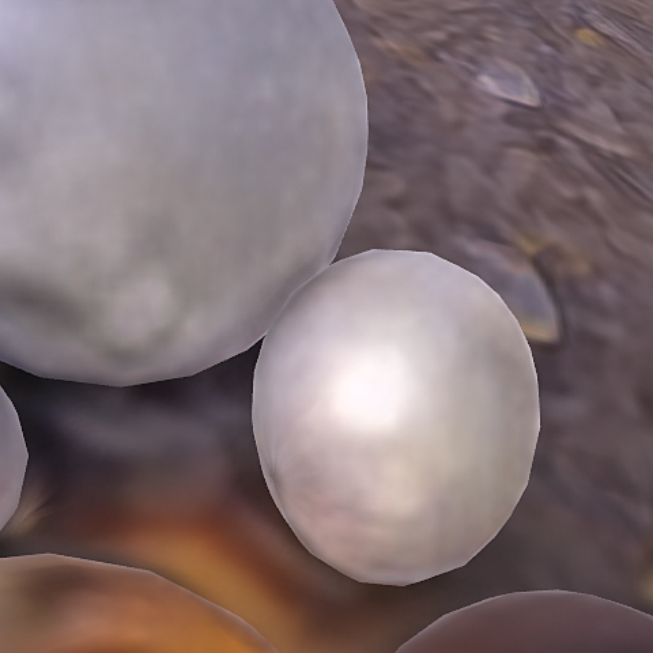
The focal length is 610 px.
Question: Looking at the whitish round vegetable @ 419,460, how wide is it (millimeters)? Return JSON.
Answer: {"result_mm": 54}

